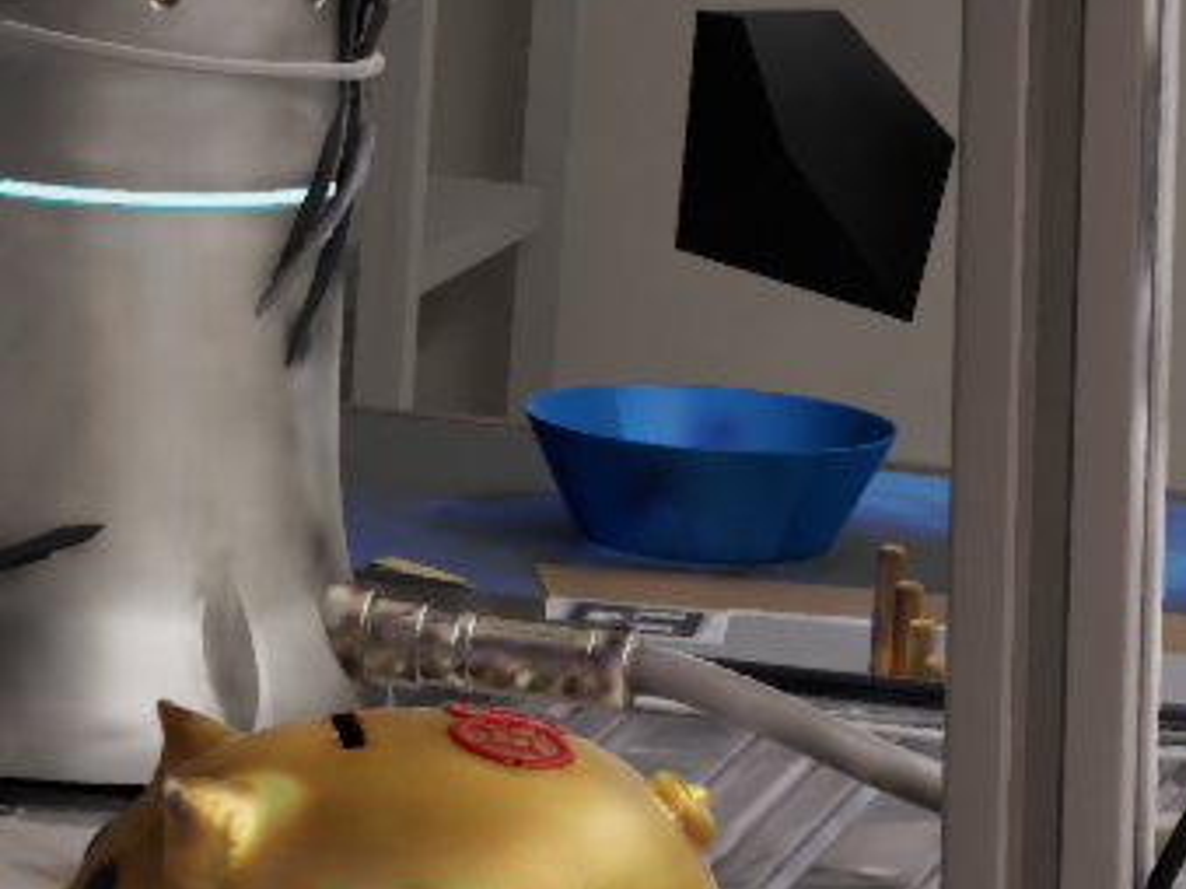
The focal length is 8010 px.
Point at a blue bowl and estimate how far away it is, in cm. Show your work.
Position in the image: (627, 463)
Opposite edges: (552, 474), (873, 474)
Size in pixels = 873 - 552 = 321 px
Physical size: about 12.6 cm
Distance = focal length * physical size / size in pixels = 8010 * 12.6 / 321 = 314.4 cm
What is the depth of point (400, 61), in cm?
454.6
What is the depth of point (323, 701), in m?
2.142
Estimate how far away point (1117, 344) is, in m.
1.326
